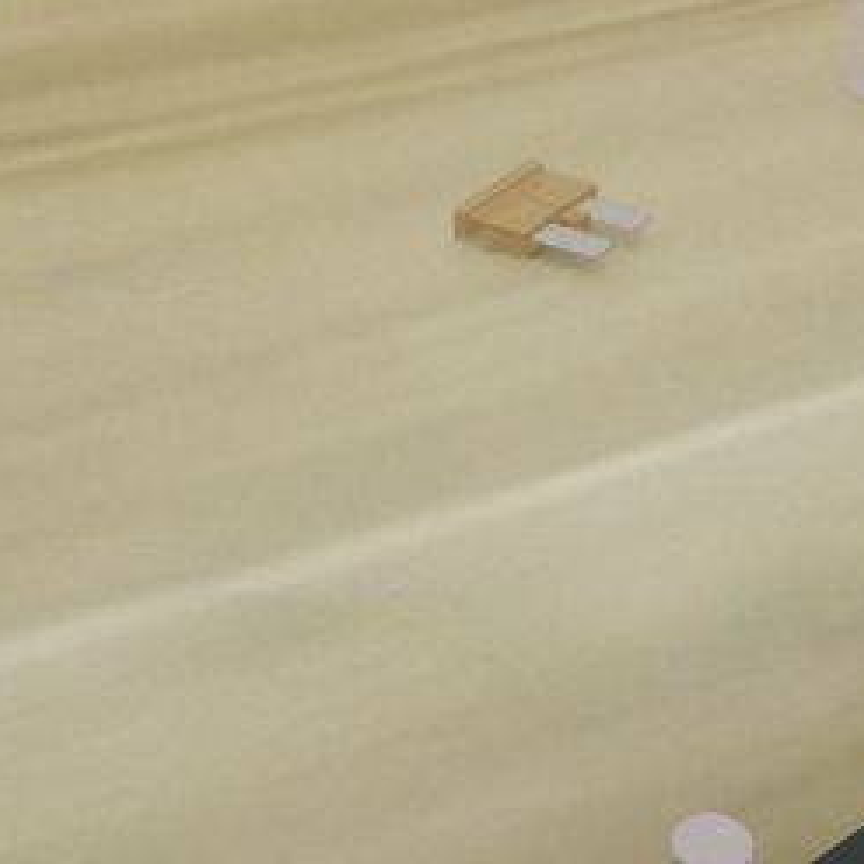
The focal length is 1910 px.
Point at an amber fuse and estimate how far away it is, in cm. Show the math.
Pixel: (512, 218)
Edges: (458, 204), (650, 214)
Span in pixels = √((650 − 458)² + (214 − 204)²) = 192 px
Real span ≈ 2.4 cm
Distance from the camera = focal length × real span / span in pixels = 1910 × 2.4 / 192 = 23.9 cm
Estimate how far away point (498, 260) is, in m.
0.23
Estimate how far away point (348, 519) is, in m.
0.18
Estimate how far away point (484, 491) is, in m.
0.19
